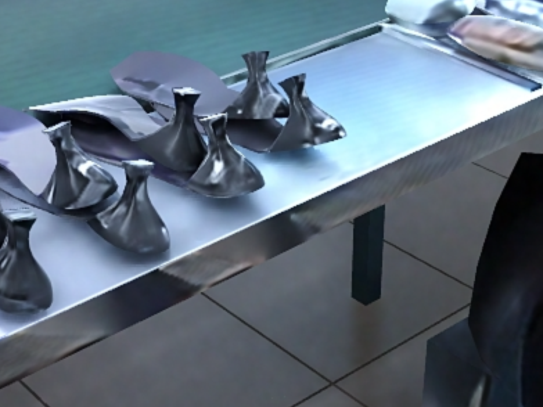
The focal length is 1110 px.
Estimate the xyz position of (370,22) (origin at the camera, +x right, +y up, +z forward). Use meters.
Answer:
(0.103, 0.189, 1.163)

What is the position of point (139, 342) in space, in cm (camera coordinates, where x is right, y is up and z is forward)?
(-24.2, -25.5, 201.9)

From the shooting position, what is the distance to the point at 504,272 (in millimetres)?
1450

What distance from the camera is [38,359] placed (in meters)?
0.687

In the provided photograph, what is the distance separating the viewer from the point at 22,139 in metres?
0.866

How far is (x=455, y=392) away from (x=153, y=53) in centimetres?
83.4

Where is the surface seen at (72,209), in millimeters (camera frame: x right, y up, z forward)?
(-142, -4, 787)

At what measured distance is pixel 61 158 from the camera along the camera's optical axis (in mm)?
776

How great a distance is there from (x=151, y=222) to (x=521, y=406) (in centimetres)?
95.8

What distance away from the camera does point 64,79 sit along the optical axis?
1.045 meters

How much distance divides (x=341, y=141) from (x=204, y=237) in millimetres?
176

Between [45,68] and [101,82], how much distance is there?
0.069m

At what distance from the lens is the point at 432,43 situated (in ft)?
3.434

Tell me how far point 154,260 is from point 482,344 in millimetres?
916

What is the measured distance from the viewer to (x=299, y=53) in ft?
3.492

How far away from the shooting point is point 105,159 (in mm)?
857

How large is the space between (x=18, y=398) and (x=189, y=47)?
98.2 centimetres

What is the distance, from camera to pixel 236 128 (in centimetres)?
90.2
